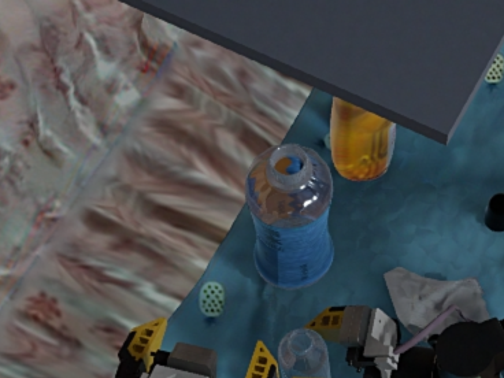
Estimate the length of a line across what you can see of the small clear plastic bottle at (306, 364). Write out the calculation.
Physical size ≈ 5.0 cm
Endpoints: (280, 369), (328, 361)
Size in the image = √((328 - 280)² + (369 - 361)²) = 49 px
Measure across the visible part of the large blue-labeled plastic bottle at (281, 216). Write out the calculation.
Physical size ≈ 7.9 cm
Endpoints: (253, 217), (328, 216)
Size in the image = √((328 - 253)² + (217 - 216)²) = 75 px
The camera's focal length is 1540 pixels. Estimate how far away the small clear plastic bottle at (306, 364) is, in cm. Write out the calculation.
Distance = focal length · physical size / size in the image = 1540 · 5.0 / 49 = 157.1 cm
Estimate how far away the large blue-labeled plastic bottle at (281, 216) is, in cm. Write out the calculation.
Distance = focal length · physical size / size in the image = 1540 · 7.9 / 75 = 162.2 cm
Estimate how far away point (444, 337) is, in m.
1.487
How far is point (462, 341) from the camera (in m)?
1.483
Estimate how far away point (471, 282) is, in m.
1.668
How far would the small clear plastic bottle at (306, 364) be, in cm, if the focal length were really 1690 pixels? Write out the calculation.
Distance = focal length · physical size / size in the image = 1690 · 5.0 / 49 = 172.4 cm
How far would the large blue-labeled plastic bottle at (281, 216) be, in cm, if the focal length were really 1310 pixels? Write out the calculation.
Distance = focal length · physical size / size in the image = 1310 · 7.9 / 75 = 138.0 cm
